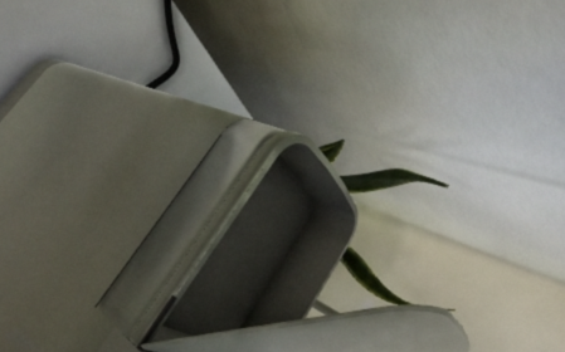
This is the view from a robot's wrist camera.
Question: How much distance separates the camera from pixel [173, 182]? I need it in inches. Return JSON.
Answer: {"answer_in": 8.5}

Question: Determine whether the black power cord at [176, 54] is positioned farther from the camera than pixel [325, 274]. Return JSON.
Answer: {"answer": true}

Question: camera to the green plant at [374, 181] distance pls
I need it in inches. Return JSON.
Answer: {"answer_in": 13.3}

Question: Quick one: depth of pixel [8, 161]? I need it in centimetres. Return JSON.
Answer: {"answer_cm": 31.1}

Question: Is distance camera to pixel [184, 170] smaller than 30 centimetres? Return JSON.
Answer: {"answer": true}

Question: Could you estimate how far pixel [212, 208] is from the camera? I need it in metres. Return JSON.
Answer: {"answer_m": 0.194}

